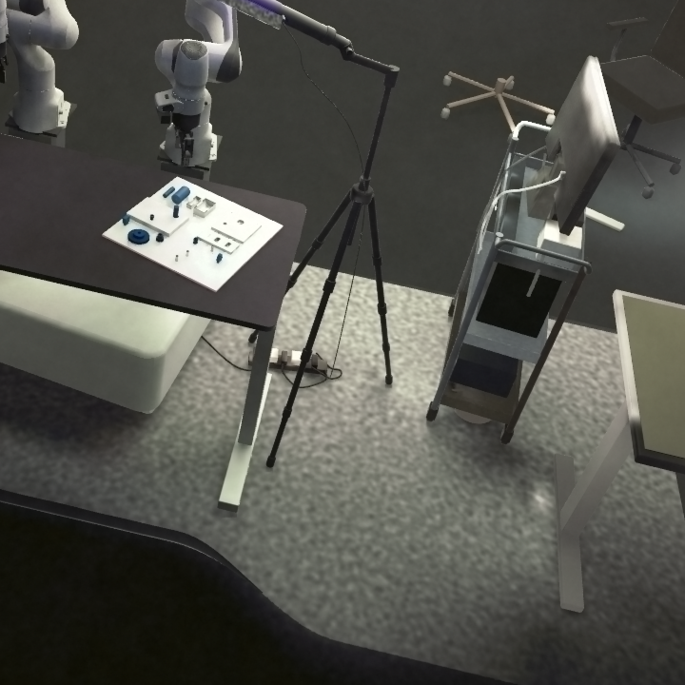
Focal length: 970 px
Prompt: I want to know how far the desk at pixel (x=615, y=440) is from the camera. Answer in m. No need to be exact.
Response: The camera is 3.0 metres from the desk at pixel (x=615, y=440).

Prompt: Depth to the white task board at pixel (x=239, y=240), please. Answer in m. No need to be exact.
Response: It's 2.8 metres away.

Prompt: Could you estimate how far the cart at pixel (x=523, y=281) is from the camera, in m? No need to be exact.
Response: Roughly 3.3 metres.

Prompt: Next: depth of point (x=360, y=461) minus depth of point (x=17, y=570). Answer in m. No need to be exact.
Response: Just about 0.6 metres.

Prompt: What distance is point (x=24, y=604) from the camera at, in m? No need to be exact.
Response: Approximately 2.8 metres.

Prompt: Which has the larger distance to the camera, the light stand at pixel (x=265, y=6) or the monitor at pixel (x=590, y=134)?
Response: Farther: the monitor

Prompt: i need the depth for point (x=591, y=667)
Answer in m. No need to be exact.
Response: The camera is 3.0 metres from point (x=591, y=667).

